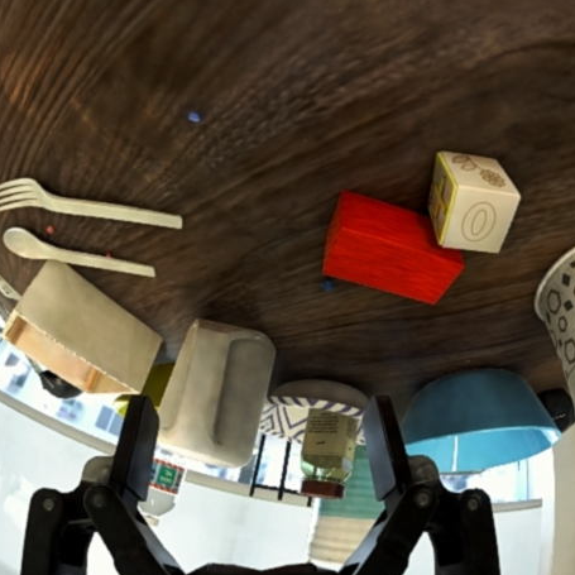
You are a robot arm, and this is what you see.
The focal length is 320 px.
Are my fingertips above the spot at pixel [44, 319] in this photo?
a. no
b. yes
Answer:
a.
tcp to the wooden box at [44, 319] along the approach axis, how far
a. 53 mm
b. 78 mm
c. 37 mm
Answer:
b.
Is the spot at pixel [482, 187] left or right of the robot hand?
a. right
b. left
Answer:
a.
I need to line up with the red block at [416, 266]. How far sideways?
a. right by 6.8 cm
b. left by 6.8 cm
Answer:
a.
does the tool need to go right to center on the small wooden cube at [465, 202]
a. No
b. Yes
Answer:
b.
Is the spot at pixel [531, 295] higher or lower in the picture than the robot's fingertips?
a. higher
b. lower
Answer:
a.
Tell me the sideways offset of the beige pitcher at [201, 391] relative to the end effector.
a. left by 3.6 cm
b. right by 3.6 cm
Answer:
a.
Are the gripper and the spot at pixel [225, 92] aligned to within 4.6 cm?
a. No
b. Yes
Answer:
a.
